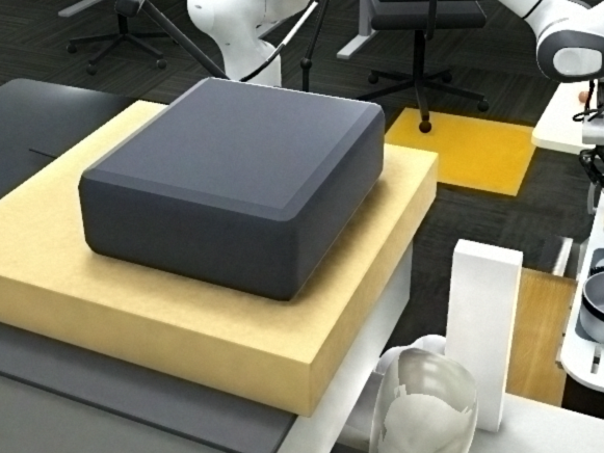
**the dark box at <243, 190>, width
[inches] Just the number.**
7.2

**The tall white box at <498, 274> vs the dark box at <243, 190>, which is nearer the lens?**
dark box

